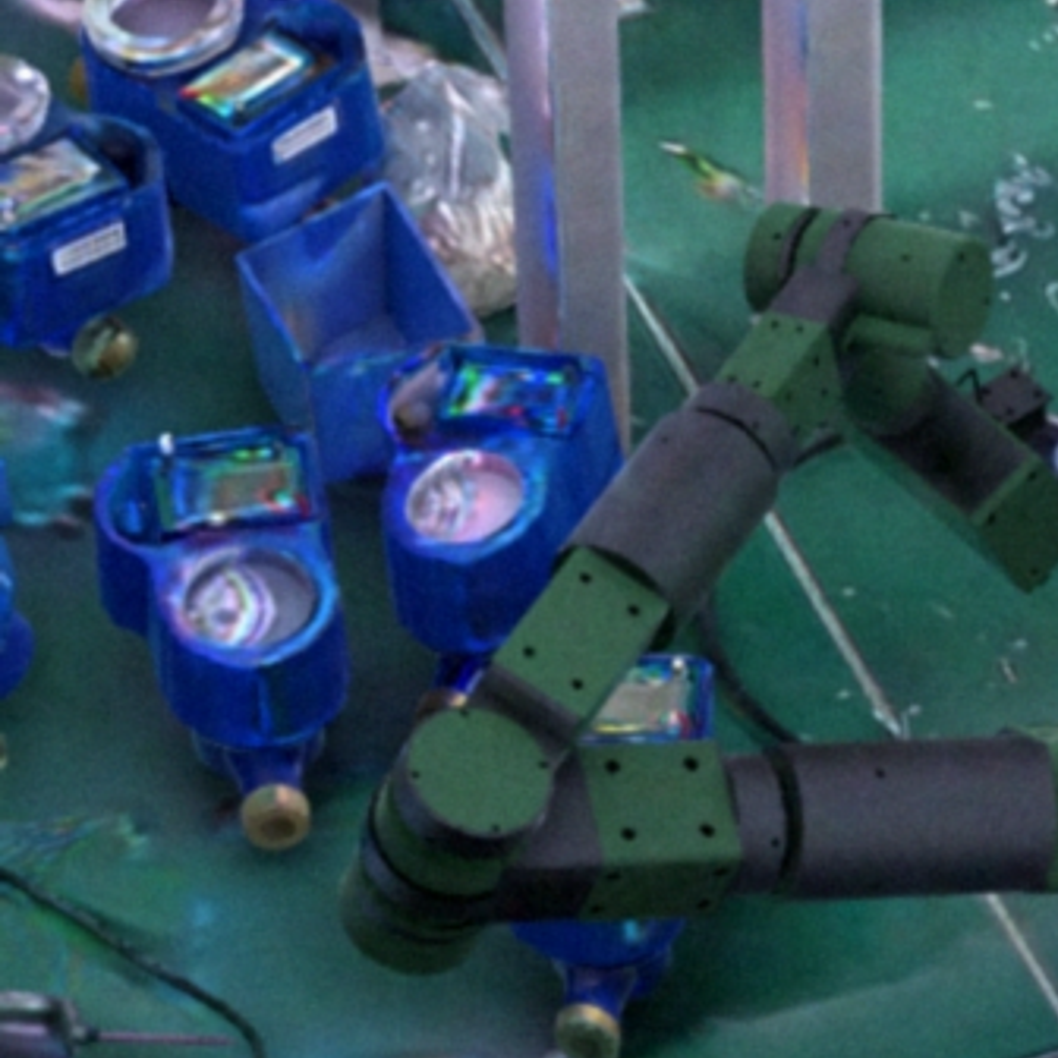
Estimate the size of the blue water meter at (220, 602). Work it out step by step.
Actual span ≈ 19.6 cm
Edges: (197, 437), (255, 843)
Apparent span = sqrt((255 - 197)^2 + (843 - 437)^2) = 410 px
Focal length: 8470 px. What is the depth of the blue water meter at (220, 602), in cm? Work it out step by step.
Distance from the camera = focal length * actual span / apparent span = 8470 * 19.6 / 410 = 404.9 cm
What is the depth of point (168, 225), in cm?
402.6
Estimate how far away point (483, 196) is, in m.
4.102
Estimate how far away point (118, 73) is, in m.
4.049
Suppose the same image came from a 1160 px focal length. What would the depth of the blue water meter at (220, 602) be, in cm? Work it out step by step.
Distance from the camera = focal length * actual span / apparent span = 1160 * 19.6 / 410 = 55.5 cm
